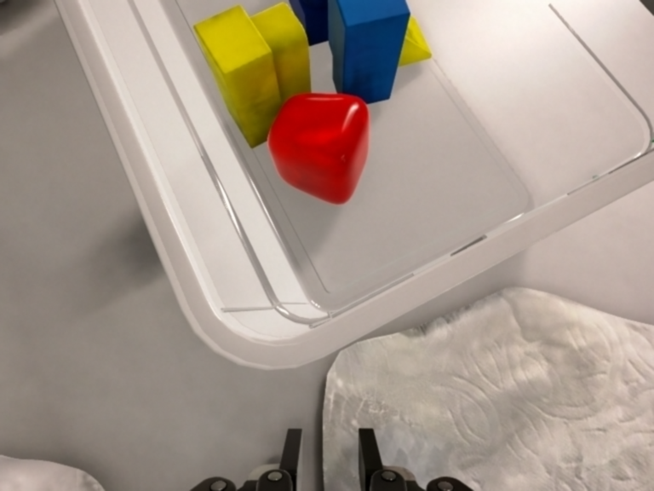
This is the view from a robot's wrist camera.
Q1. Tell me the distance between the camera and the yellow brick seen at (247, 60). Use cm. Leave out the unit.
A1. 15.7

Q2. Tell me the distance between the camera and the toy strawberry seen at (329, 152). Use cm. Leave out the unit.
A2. 16.0

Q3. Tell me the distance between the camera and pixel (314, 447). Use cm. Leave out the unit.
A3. 17.8

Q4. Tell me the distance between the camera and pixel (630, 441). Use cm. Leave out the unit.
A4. 17.2

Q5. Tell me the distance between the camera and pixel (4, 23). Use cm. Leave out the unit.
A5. 24.6

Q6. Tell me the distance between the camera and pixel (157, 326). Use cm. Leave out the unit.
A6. 19.3

